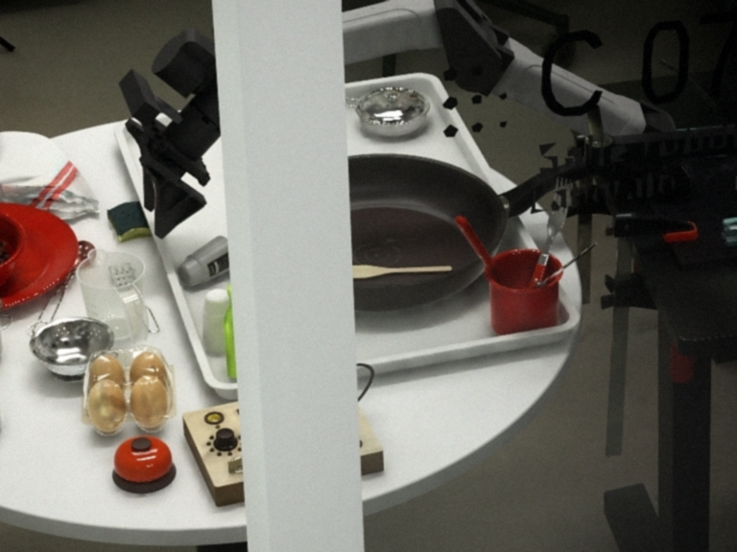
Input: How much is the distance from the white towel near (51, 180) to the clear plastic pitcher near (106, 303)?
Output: 0.34 m
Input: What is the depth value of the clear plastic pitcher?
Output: 3.13 m
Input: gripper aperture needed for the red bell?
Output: 0.07 m
